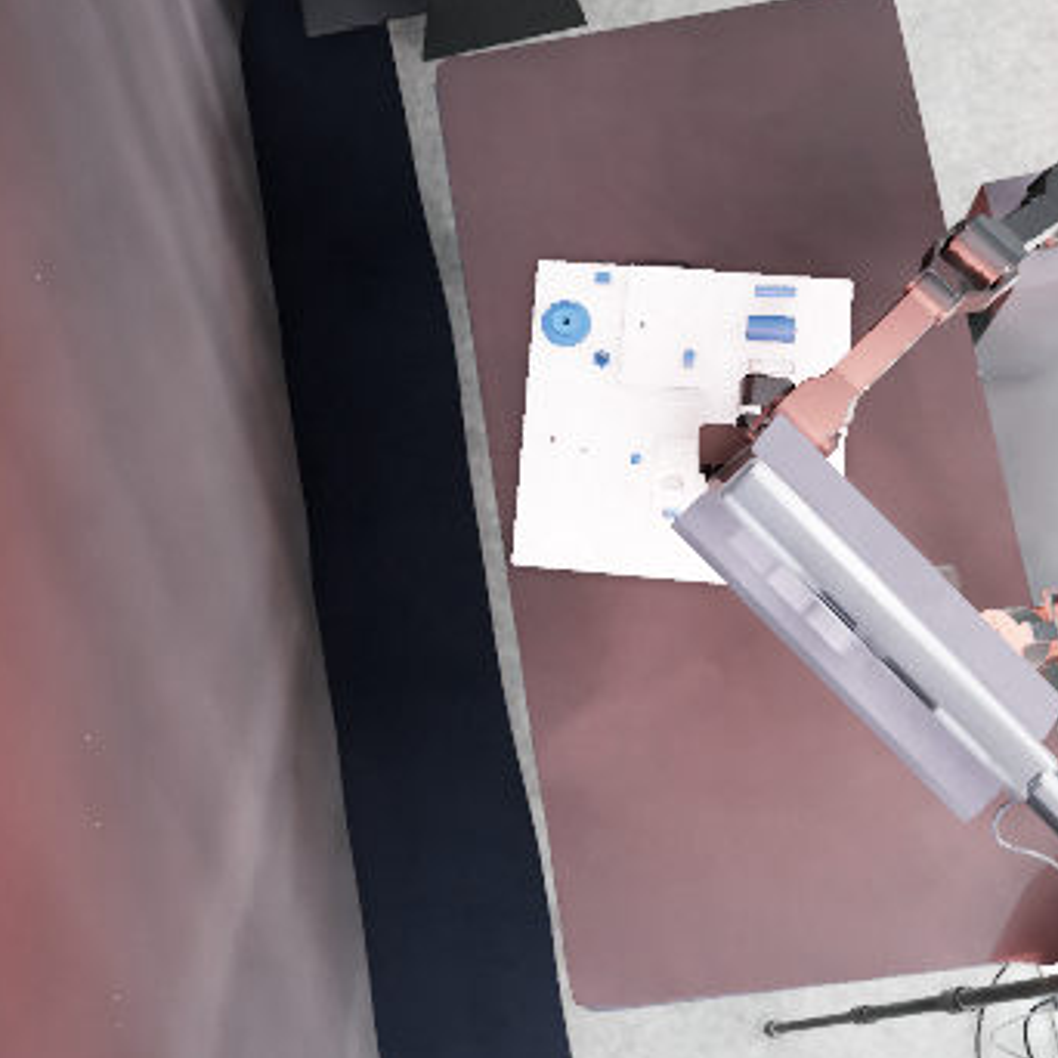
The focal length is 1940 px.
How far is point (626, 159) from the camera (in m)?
2.465
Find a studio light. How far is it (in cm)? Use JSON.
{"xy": [821, 604], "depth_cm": 169.4}
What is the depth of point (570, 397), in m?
2.389
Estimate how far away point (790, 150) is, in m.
2.435
